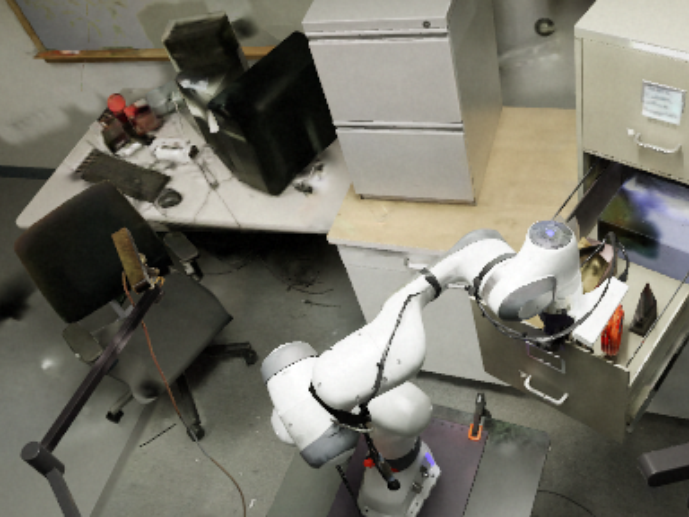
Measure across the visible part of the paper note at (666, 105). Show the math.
True span ≈ 7.3 cm
Edges: (644, 99), (681, 109)
Span in the image = √((681 − 644)² + (109 − 99)²) = 38 px
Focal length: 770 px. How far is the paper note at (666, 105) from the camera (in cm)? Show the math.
Distance = focal length × true span / span in the image = 770 × 7.3 / 38 = 147.9 cm
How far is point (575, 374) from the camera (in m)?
1.554
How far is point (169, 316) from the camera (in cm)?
295.6
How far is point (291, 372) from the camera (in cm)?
127.1
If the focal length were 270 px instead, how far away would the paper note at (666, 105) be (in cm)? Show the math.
Distance = focal length × true span / span in the image = 270 × 7.3 / 38 = 51.9 cm
